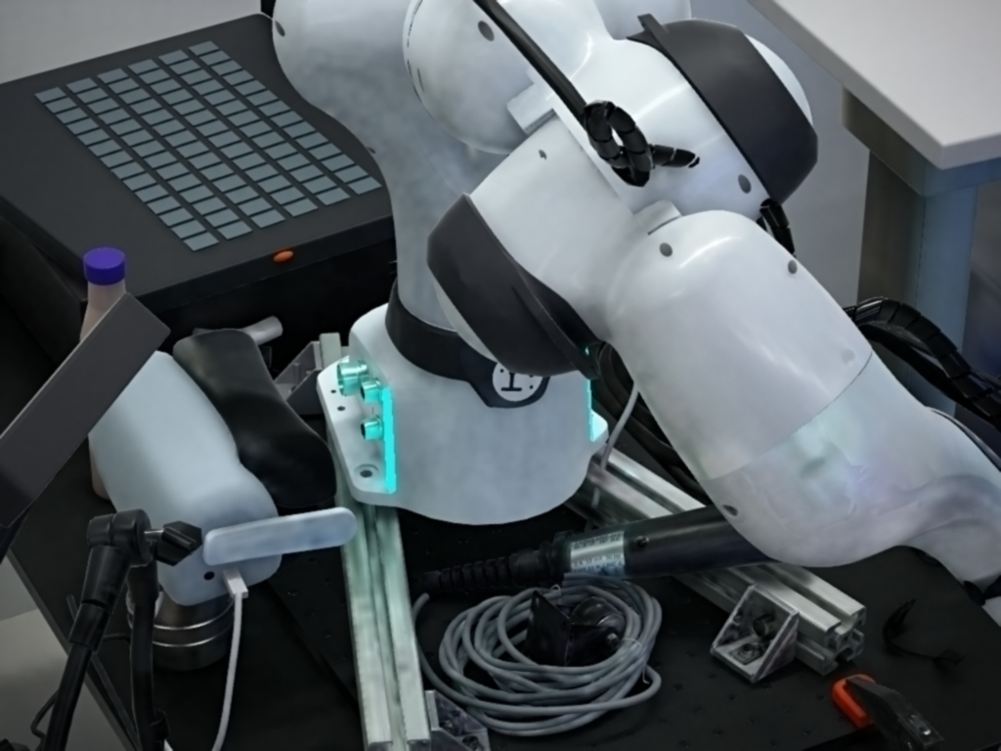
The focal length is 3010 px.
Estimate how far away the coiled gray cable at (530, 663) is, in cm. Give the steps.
Physical size ≈ 15.0 cm
Endpoints: (443, 693), (661, 619)
Apparent size = sqrt((661 - 443)^2 + (693 - 619)^2) = 230 px
Distance = focal length * physical size / apparent size = 3010 * 15.0 / 230 = 196.3 cm
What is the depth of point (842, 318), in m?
1.481
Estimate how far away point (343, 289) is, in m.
2.237
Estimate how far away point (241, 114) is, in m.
2.345
